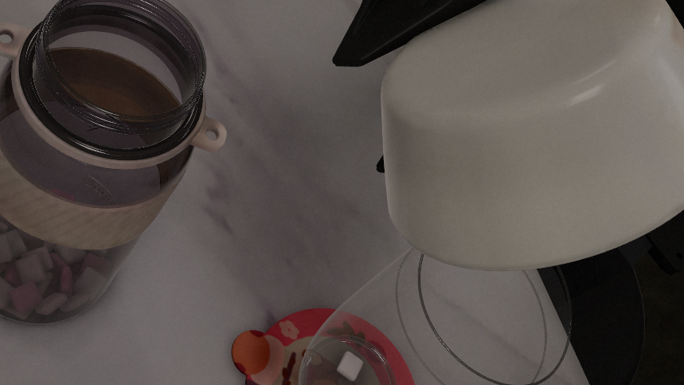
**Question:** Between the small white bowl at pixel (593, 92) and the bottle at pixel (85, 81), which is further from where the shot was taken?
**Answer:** the bottle

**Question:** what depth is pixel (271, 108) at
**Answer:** 597 millimetres

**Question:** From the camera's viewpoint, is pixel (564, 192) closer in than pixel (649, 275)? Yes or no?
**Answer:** yes

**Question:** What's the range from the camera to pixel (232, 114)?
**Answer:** 580 millimetres

